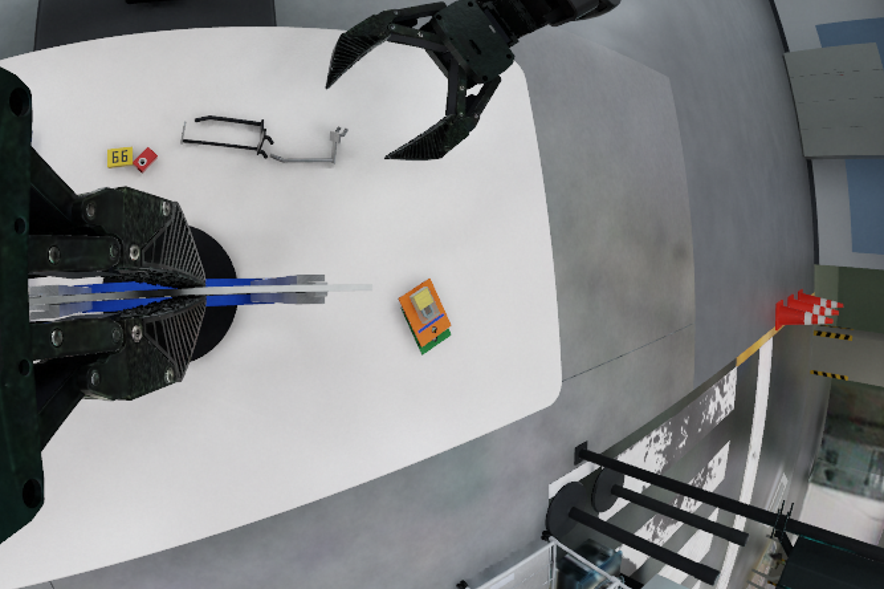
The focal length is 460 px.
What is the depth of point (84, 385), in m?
0.097
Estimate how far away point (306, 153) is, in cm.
49.6
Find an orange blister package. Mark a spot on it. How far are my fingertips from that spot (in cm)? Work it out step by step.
Where the fingertips would meet: at (191, 291), depth ≈ 18.9 cm
Orange blister package: at (415, 307), depth ≈ 57.3 cm
Forward = object depth - fingertip depth = 57.3 - 18.9 = 38.4 cm
Right of the fingertips ≈ 11.4 cm
Down from the fingertips ≈ -3.5 cm
Distance = √(forward² + right² + down²) = √(38.4² + 11.4² + (-3.5)²) = 40.2 cm
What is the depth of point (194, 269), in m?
0.166
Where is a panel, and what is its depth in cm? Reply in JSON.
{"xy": [320, 287], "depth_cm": 19.9}
